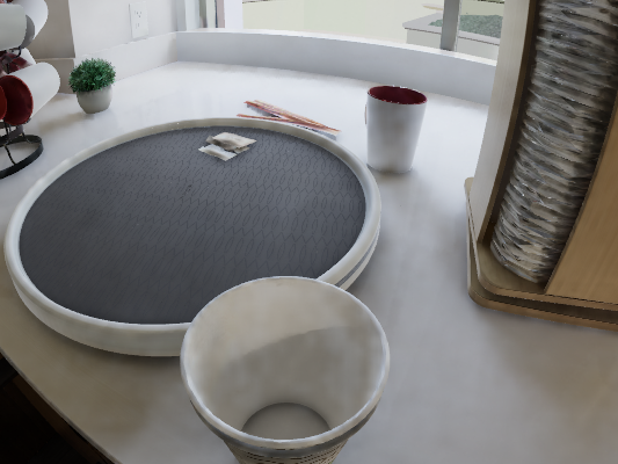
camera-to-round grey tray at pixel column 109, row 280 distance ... 12.5in
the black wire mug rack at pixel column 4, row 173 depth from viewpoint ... 20.0in
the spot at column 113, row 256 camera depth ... 13.5in
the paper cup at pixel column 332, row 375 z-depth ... 8.3in
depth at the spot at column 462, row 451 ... 8.9in
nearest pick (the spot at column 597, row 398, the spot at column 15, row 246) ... The spot at column 597, row 398
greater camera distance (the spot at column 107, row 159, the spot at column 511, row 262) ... The spot at column 107, row 159
